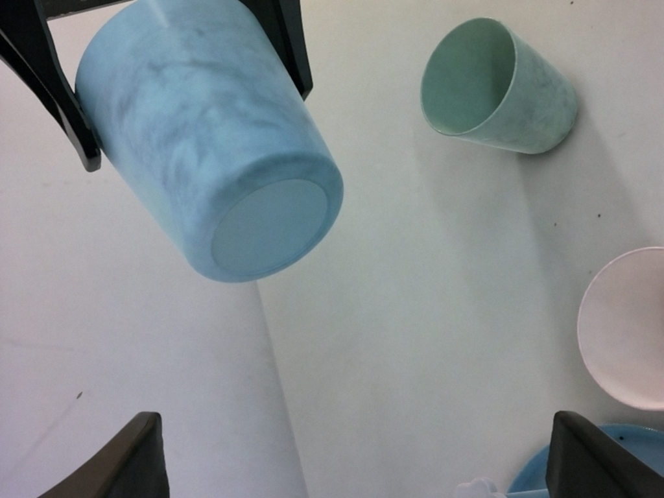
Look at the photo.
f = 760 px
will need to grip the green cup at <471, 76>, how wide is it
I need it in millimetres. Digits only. 70
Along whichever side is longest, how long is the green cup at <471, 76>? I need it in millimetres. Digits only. 101
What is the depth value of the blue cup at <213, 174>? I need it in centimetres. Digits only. 22.3
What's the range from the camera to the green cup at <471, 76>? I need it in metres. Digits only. 0.514
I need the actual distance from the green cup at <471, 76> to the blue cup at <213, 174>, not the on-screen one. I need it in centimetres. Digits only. 33.2
